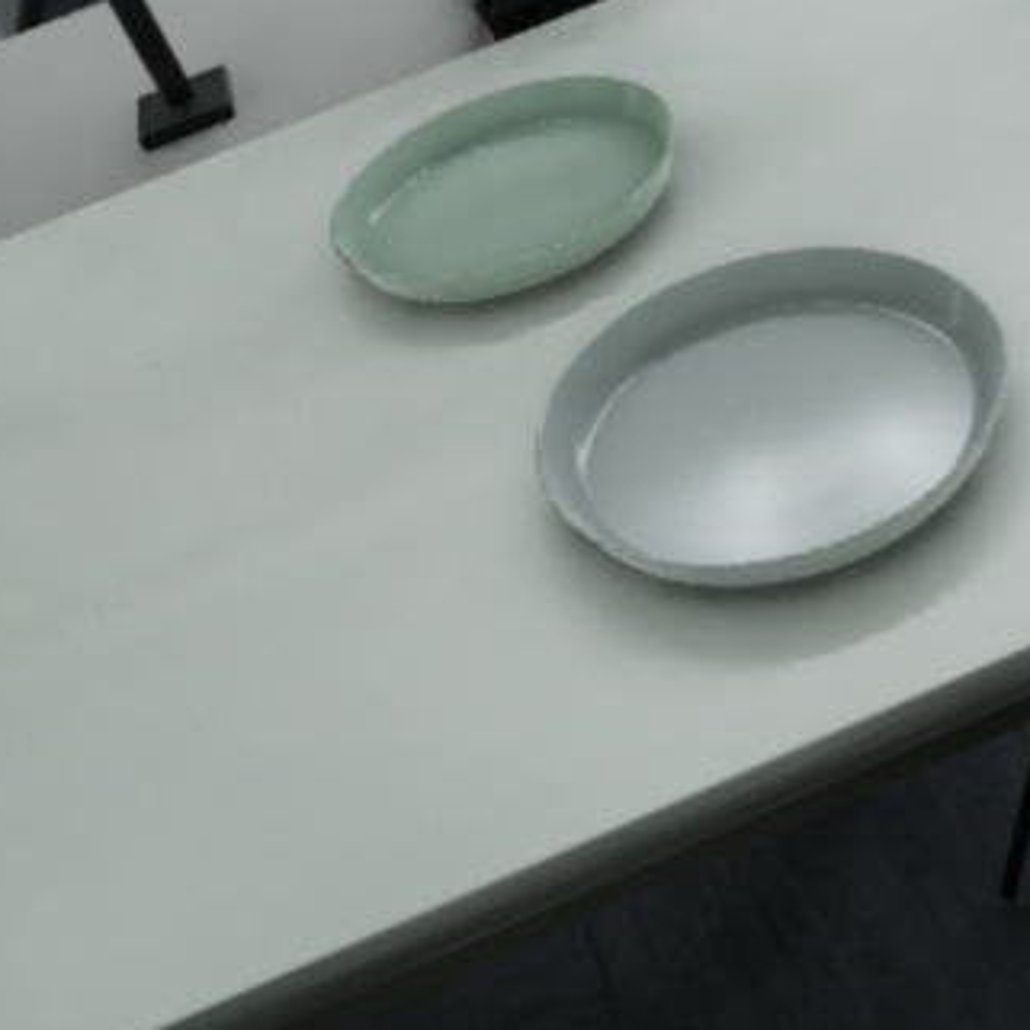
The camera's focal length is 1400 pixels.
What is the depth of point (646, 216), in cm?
69.2
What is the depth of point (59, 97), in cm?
112.7
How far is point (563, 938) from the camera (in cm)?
127.4
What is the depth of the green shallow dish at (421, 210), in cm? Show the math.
True size ≈ 18.3 cm
Edge pixels: (334, 247), (673, 134)
Size in the image = √((673 − 334)² + (247 − 134)²) = 357 px
Depth = focal length × true size / size in the image = 1400 × 18.3 / 357 = 71.8 cm
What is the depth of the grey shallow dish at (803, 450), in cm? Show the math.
True size ≈ 18.5 cm
Edge pixels: (546, 493), (1007, 339)
Size in the image = √((1007 − 546)² + (493 − 339)²) = 486 px
Depth = focal length × true size / size in the image = 1400 × 18.5 / 486 = 53.3 cm
